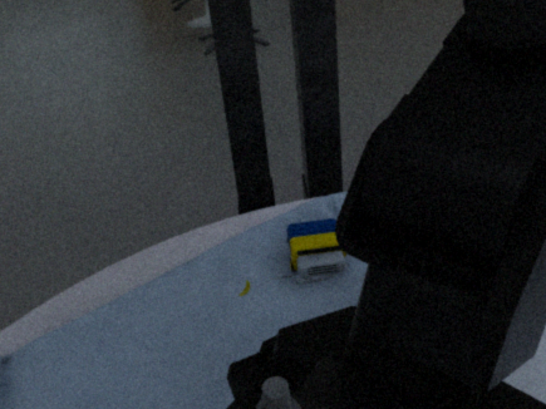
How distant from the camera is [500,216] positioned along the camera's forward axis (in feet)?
0.573

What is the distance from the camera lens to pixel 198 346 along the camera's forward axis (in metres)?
0.392

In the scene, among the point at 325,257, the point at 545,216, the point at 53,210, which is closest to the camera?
the point at 545,216

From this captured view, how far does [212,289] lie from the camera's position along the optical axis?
0.440 m

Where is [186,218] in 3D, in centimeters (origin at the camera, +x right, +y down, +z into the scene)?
(-29.5, 4.9, 189.6)

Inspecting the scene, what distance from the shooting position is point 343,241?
0.713ft

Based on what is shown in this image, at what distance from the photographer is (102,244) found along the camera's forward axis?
1.815m

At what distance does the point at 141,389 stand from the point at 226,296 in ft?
0.316

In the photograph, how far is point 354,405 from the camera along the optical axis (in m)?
0.190

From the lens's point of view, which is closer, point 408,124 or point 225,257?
point 408,124

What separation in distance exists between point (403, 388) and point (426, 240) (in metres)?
0.056

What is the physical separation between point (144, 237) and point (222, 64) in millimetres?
1262

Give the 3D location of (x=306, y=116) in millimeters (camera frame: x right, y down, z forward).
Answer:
(42, -109, 681)

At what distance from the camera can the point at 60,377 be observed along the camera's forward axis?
374mm

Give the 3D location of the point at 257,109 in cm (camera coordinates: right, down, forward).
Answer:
(-1.8, -11.5, 67.3)

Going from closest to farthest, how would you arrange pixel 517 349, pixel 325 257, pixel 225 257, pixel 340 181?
pixel 517 349 < pixel 325 257 < pixel 225 257 < pixel 340 181

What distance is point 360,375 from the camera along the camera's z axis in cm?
21.1

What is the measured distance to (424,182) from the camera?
19.2 cm

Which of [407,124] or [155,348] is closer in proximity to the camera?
[407,124]

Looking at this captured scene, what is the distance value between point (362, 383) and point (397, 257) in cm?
4.9

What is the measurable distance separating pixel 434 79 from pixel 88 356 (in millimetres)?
306

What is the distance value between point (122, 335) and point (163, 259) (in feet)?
0.389

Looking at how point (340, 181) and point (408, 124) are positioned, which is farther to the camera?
point (340, 181)
